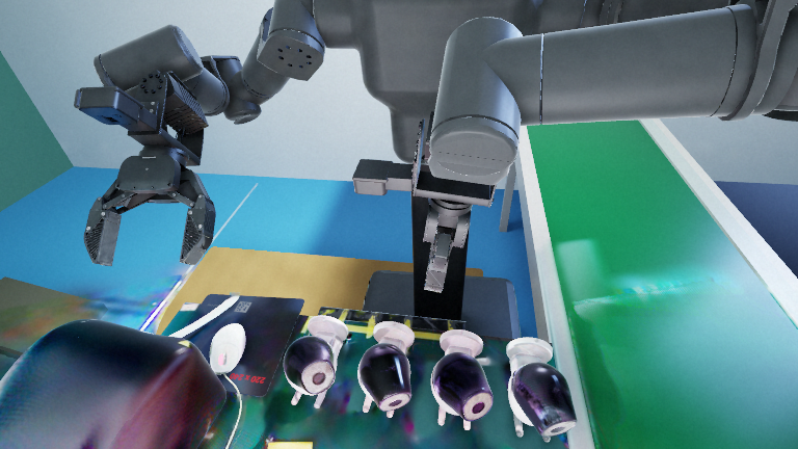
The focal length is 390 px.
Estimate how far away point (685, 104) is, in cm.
28.5
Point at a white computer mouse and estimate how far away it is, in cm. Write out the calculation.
Location: (221, 354)
Edge pixels: (227, 325), (227, 373)
Apparent size = 373 − 325 = 48 px
Actual size ≈ 9.3 cm
Depth = focal length × actual size / apparent size = 390 × 9.3 / 48 = 75.6 cm
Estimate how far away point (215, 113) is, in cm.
77.2
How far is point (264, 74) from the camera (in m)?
0.718
